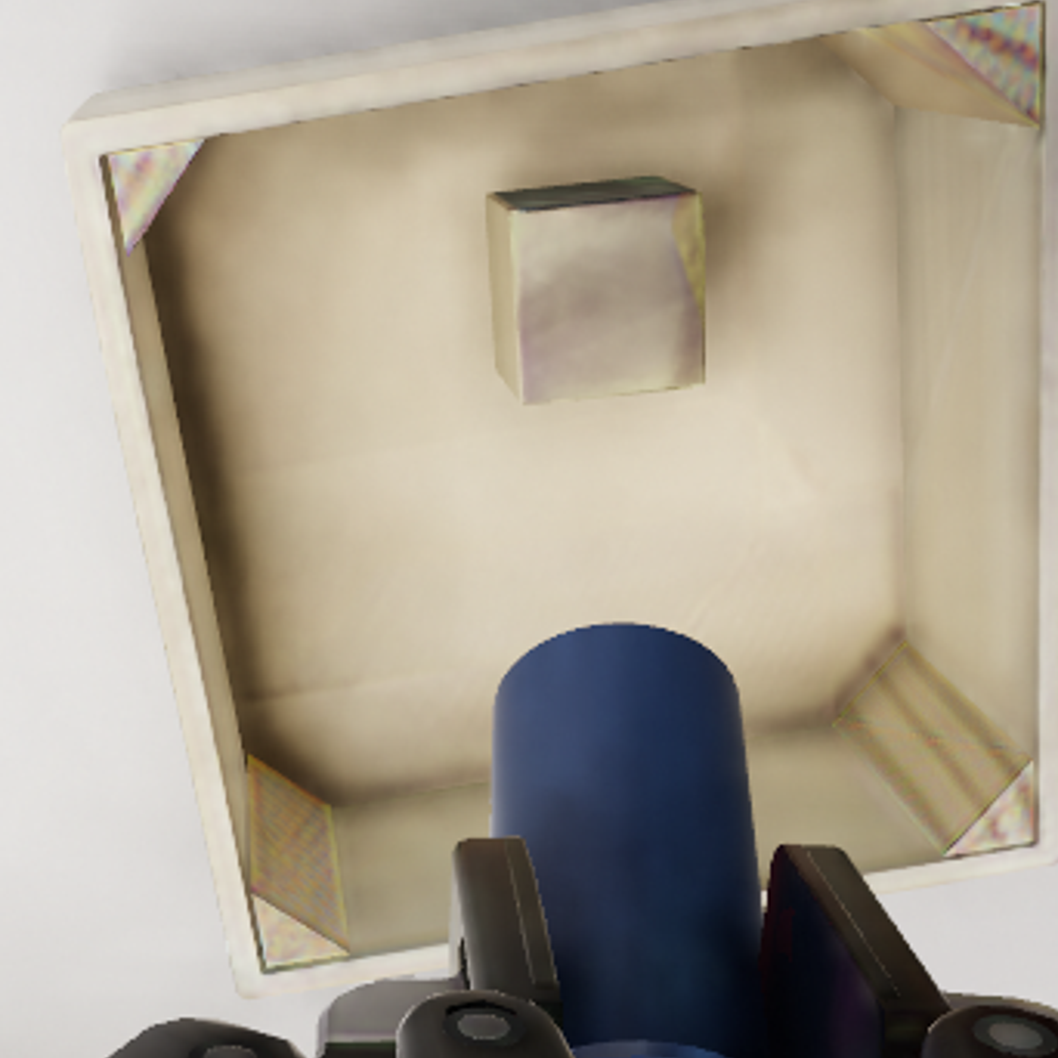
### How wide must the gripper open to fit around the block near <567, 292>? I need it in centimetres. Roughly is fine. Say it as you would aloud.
Three centimetres

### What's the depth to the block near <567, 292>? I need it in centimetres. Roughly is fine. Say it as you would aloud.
Twenty-six centimetres

